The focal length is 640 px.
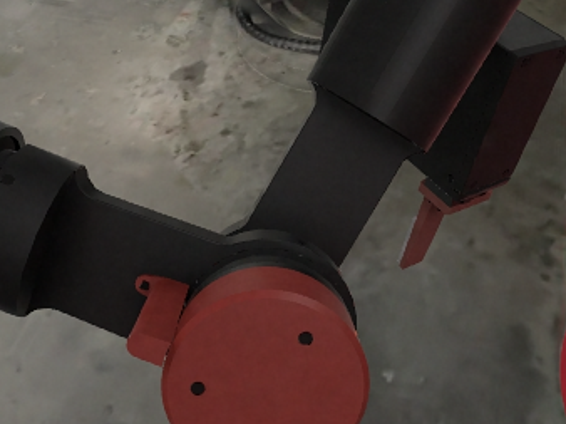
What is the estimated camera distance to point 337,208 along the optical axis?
27.2 centimetres

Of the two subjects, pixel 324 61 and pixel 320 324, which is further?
pixel 324 61

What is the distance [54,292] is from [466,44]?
0.584 feet

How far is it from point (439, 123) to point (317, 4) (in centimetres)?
102.2

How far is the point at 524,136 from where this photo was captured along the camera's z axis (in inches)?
13.72

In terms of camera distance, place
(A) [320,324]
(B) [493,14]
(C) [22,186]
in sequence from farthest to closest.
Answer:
(B) [493,14], (C) [22,186], (A) [320,324]

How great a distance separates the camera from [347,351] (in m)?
0.184

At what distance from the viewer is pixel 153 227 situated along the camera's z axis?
0.750ft

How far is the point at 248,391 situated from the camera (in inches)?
7.30

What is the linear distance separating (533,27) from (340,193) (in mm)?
143

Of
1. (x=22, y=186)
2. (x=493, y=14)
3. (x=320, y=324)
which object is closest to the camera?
(x=320, y=324)

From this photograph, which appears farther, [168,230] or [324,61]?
[324,61]

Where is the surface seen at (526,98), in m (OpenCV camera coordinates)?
(0.123, -0.057, 0.324)

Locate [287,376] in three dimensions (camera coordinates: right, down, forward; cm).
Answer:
(0.1, 4.9, 18.5)

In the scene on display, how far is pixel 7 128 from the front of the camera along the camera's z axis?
0.744 feet

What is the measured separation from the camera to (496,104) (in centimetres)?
31.3

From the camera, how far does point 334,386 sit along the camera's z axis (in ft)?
0.610

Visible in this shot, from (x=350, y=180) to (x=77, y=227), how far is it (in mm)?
111

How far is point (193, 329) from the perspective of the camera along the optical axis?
0.595 feet

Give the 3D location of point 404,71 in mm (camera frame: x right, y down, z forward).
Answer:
(45, -52, 242)

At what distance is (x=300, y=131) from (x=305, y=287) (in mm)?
92

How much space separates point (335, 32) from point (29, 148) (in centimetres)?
12.4

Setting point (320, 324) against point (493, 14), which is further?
point (493, 14)
